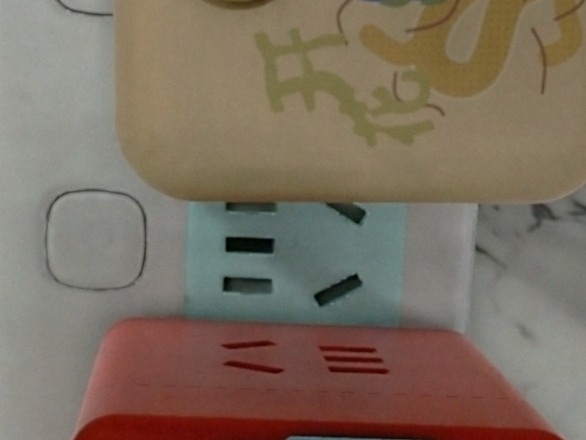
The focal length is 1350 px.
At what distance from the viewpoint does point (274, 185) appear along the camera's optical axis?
151 mm

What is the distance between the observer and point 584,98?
152 millimetres

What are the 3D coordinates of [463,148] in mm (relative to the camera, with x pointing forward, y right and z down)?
(151, 19, -8)

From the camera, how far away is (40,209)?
0.21 metres

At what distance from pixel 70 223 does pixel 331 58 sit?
0.237ft

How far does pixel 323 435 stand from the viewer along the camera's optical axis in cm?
15.3

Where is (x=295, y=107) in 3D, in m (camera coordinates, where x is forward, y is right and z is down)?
(0.149, 0.000, -0.012)

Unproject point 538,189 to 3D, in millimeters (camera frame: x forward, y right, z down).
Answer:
(154, 28, -3)

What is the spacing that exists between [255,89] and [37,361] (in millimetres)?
80

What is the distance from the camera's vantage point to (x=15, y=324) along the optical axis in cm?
20.9

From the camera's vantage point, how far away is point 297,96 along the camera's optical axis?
0.487 feet

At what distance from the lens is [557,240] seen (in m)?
0.24

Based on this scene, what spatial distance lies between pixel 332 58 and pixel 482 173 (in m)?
0.02

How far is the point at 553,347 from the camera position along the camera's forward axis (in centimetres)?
24.7

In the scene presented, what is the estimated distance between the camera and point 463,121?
0.495 ft

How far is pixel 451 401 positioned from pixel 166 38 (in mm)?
58
